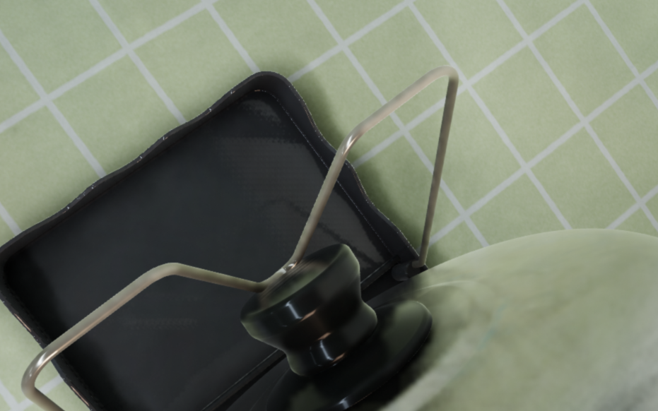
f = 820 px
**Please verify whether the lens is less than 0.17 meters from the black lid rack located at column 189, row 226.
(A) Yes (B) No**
(B)

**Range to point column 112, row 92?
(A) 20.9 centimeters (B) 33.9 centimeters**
(B)

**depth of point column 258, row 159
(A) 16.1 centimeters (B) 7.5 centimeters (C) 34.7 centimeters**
(C)

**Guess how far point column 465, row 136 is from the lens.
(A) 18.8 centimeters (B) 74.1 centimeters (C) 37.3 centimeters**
(C)

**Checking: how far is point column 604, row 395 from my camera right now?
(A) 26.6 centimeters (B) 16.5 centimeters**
(B)

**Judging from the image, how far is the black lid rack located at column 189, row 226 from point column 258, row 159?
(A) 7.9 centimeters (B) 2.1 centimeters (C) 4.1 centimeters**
(C)

